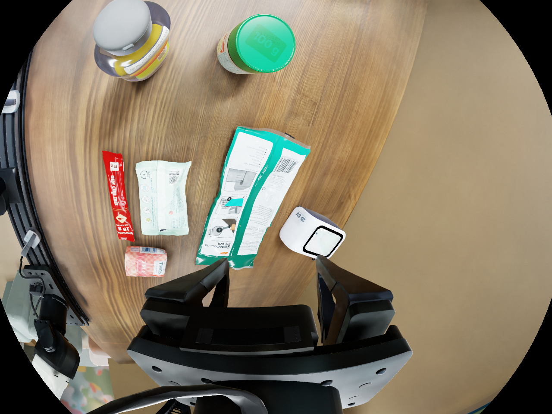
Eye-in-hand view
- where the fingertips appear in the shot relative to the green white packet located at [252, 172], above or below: Below.
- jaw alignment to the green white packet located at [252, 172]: Left by 1.4 in; up by 1.6 in.
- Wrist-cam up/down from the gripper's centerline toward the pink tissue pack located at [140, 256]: Down.
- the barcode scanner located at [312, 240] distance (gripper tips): 12.8 in.
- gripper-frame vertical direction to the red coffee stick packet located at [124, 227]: Down.
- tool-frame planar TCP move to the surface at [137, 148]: Left by 7.1 in; up by 3.7 in.
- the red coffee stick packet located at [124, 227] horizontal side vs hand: Left.
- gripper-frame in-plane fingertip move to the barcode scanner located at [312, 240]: Right by 3.5 in; down by 5.2 in.
